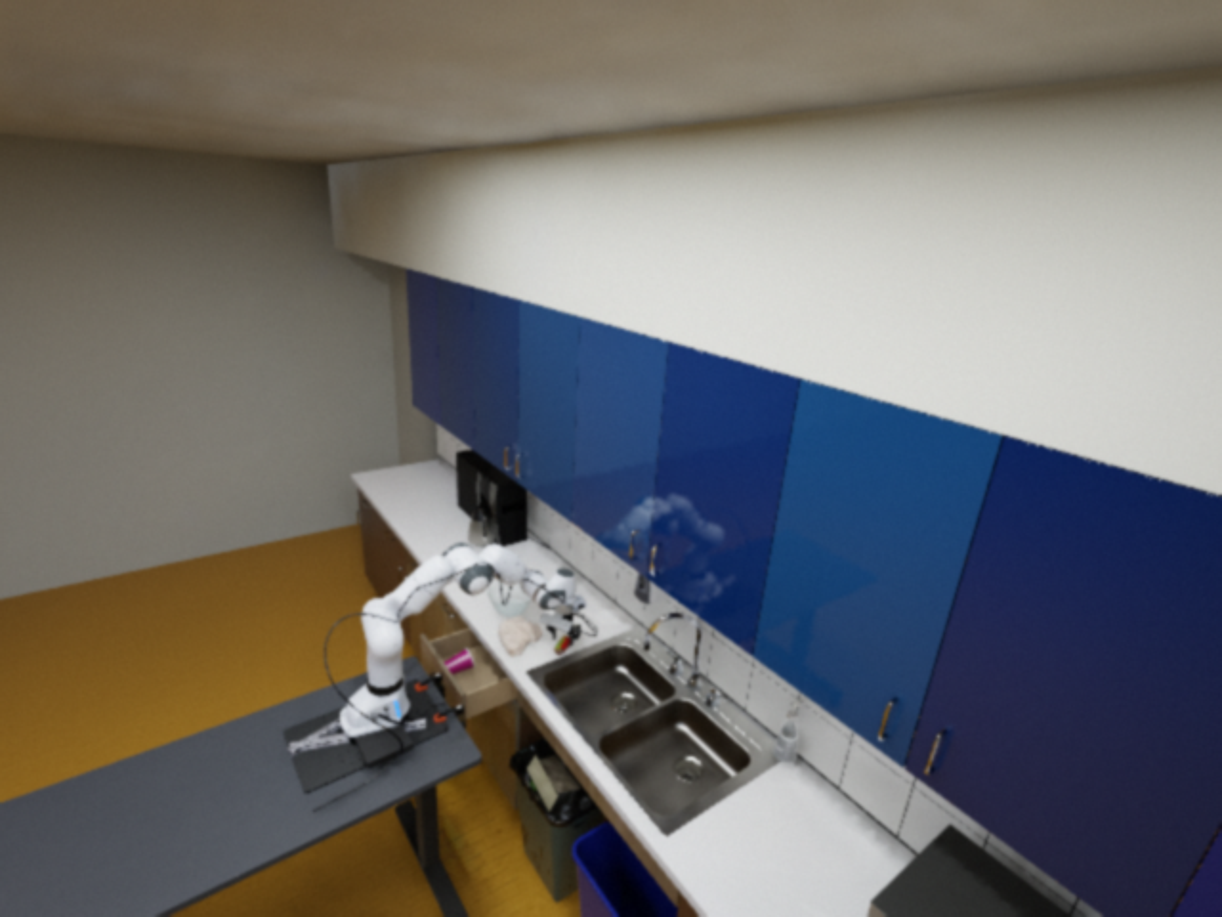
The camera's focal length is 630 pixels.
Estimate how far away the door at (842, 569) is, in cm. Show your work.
Real size ≈ 43.5 cm
Endpoints: (771, 550), (954, 601)
Apparent size = √((954 - 771)² + (601 - 550)²) = 190 px
Depth = focal length · real size / apparent size = 630 · 43.5 / 190 = 144.2 cm
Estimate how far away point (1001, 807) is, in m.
1.205
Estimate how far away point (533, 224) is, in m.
2.252
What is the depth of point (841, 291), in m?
1.308
